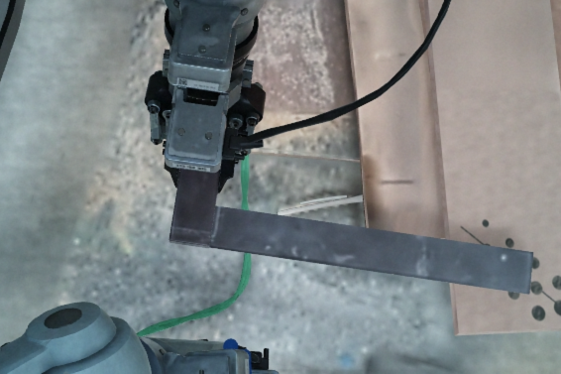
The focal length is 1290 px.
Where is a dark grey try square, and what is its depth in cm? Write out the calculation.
Position in the image: (194, 223)
Opposite edges: (174, 204), (533, 255)
Apparent size = √((533 - 174)² + (255 - 204)²) = 363 px
True size ≈ 30.5 cm
Distance = focal length × true size / apparent size = 1290 × 30.5 / 363 = 108.4 cm
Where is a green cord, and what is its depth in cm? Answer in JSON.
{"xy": [208, 312], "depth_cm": 121.9}
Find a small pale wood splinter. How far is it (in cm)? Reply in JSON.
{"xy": [290, 211], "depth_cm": 124.7}
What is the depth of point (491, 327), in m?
1.13
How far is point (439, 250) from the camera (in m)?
1.09
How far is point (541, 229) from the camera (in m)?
1.16
